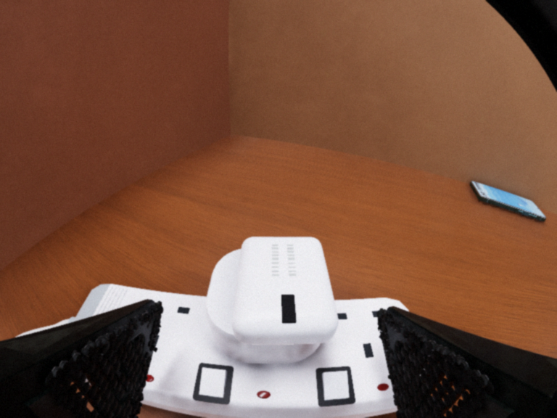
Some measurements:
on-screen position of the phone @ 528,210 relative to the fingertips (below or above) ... Above.
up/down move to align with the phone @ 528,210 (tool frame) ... Down 14 millimeters.
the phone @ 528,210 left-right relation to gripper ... Right.
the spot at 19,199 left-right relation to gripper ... Left.
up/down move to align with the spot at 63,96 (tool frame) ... Up 130 millimeters.
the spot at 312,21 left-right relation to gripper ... Right.
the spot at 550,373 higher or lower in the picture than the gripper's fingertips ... Lower.
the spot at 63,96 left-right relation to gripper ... Left.
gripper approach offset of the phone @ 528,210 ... 167 millimeters.
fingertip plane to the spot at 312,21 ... 350 millimeters.
